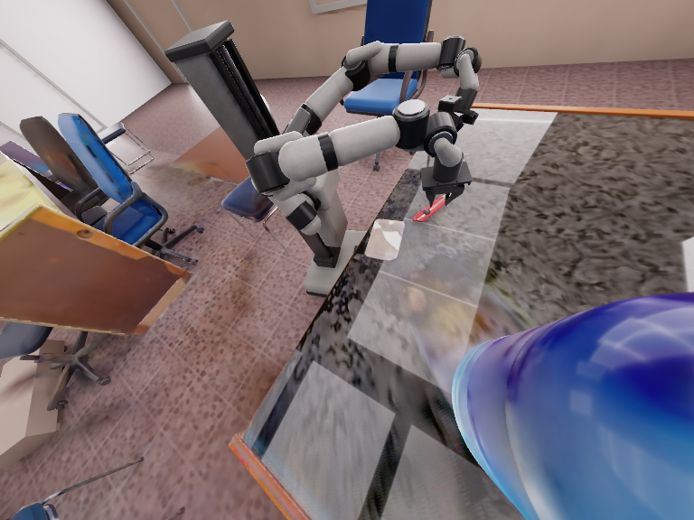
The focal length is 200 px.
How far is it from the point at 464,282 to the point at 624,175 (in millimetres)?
568

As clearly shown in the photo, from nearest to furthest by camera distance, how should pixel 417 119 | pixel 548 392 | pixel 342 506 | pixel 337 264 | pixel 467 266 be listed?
pixel 548 392, pixel 417 119, pixel 342 506, pixel 467 266, pixel 337 264

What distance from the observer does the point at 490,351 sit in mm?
314

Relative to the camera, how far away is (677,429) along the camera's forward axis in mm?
107

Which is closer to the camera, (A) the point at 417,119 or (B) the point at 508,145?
(A) the point at 417,119

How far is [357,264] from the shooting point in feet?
2.09

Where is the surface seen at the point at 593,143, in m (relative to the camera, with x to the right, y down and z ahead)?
(0.791, -0.376, 0.651)

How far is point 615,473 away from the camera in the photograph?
0.375ft

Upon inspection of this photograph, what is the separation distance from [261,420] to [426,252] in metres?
0.62

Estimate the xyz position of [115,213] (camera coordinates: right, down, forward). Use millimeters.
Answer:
(-1539, -309, 1344)

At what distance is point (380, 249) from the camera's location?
63.9 cm

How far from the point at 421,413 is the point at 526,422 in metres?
0.32

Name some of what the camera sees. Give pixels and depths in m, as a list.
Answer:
- chair (247, 199): 1.390 m
- flat rectangular card (389, 233): 0.660 m

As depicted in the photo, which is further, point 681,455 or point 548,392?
point 548,392

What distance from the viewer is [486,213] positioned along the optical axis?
2.029 feet

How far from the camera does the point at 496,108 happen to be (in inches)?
32.50

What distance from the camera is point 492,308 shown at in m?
0.50

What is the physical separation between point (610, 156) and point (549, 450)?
0.92 metres
